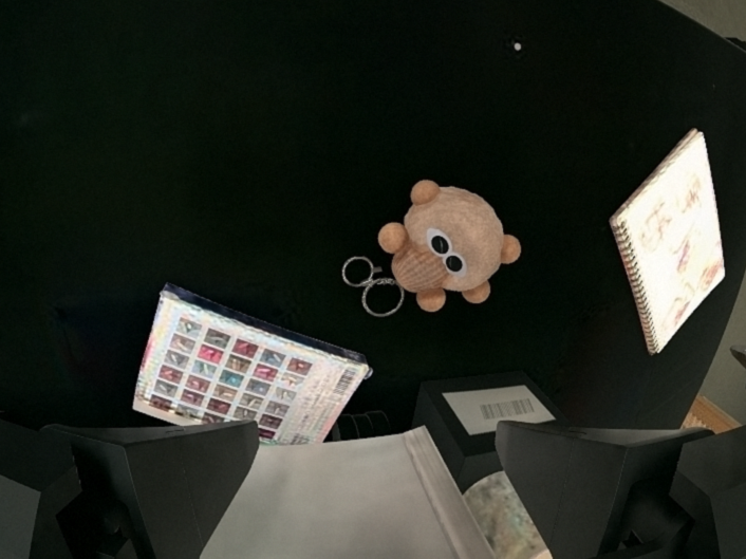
In the wrist view, the vertical jog that puts the tool tip in line with the white spiral notebook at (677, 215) is 90 millimetres up.
The off-center distance of the white spiral notebook from the gripper centerline is 293 millimetres right.
Aiming the end effector at the plush keychain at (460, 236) requires, in the camera image, a move up.
